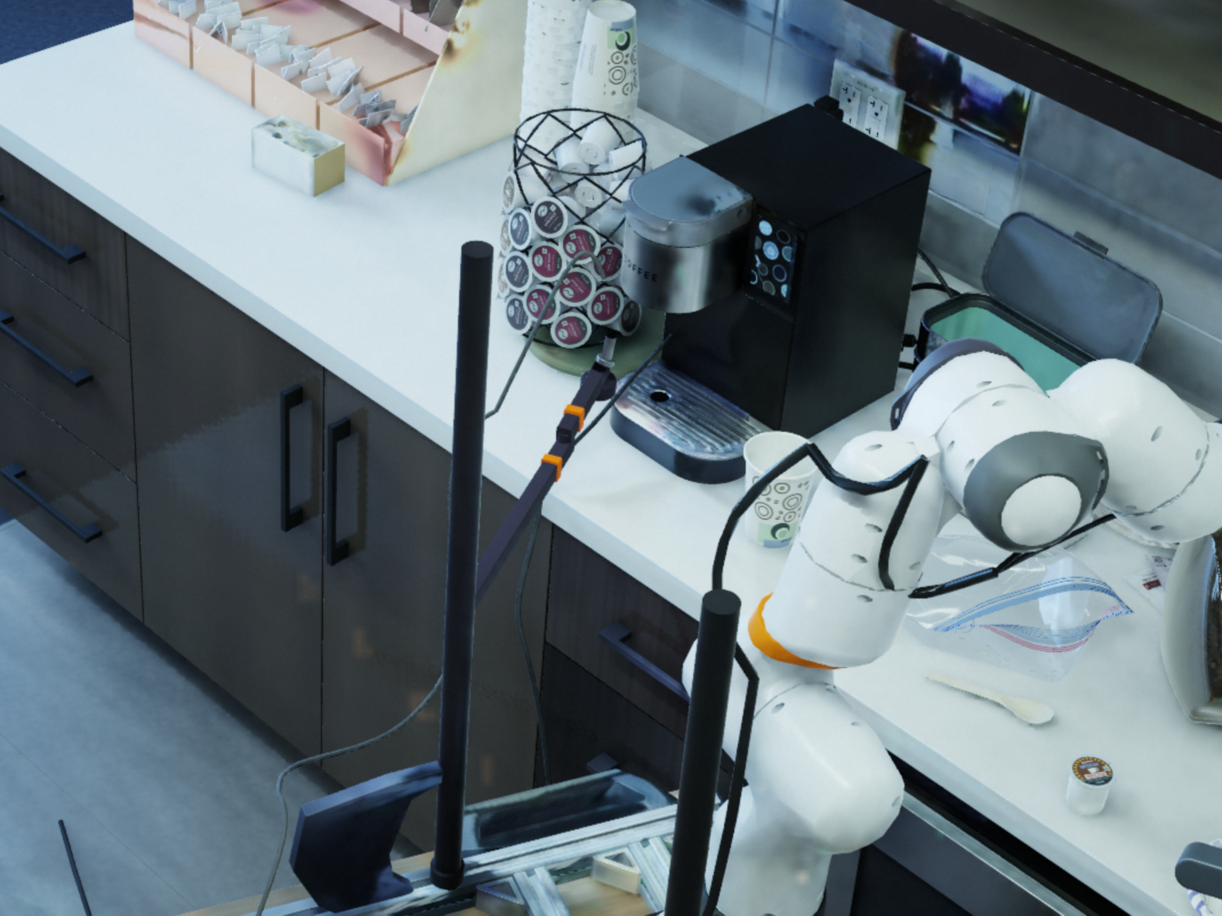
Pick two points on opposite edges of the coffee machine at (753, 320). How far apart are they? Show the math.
True size ≈ 46.2 cm
Endpoints: (726, 483), (789, 110)
Size in pixels = √((789 - 726)² + (483 - 110)²) = 378 px
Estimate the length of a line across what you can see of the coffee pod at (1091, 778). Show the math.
True size ≈ 6.2 cm
Endpoints: (1090, 815), (1093, 754)
Size in pixels = √((1093 - 1090)² + (815 - 754)²) = 61 px
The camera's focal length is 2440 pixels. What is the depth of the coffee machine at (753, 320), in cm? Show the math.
Depth = focal length × true size / size in pixels = 2440 × 46.2 / 378 = 298.2 cm
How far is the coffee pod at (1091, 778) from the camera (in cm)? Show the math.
Depth = focal length × true size / size in pixels = 2440 × 6.2 / 61 = 248.0 cm
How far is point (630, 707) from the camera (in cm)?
291.5
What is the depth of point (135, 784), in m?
3.596
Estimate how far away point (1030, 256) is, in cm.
285.2
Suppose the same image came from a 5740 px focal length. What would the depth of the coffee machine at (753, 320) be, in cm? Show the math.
Depth = focal length × true size / size in pixels = 5740 × 46.2 / 378 = 701.6 cm
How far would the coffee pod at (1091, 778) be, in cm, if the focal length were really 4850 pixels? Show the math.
Depth = focal length × true size / size in pixels = 4850 × 6.2 / 61 = 493.0 cm
